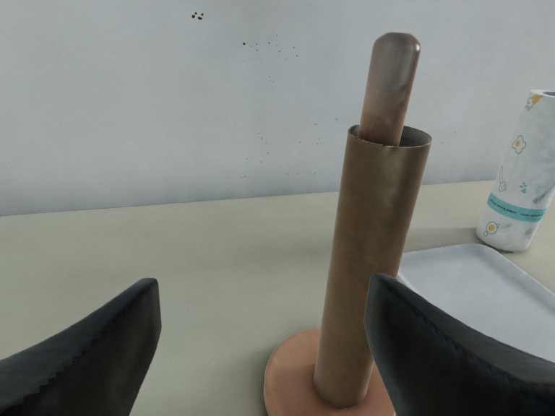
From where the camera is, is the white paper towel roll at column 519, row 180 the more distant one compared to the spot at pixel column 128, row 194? nope
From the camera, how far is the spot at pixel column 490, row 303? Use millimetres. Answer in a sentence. The distance from the camera to the spot at pixel column 490, row 303 is 473 mm.
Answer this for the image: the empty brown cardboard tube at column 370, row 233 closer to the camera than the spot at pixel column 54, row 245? yep
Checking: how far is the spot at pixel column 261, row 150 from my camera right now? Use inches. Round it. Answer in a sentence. The spot at pixel column 261, row 150 lies at roughly 26 in from the camera.
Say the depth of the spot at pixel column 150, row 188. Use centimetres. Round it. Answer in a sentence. In camera coordinates, the spot at pixel column 150, row 188 has a depth of 65 cm.
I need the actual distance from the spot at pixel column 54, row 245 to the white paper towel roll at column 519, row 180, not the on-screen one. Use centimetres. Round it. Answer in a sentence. The distance separating the spot at pixel column 54, row 245 and the white paper towel roll at column 519, row 180 is roughly 71 cm.
